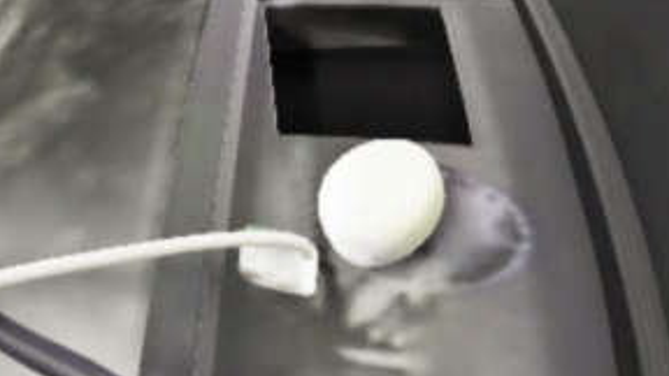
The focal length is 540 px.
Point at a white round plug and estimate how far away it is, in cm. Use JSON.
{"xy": [356, 217], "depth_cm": 12.4}
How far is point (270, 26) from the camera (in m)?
0.206
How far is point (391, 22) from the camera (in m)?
0.199
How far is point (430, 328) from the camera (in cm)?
12.3
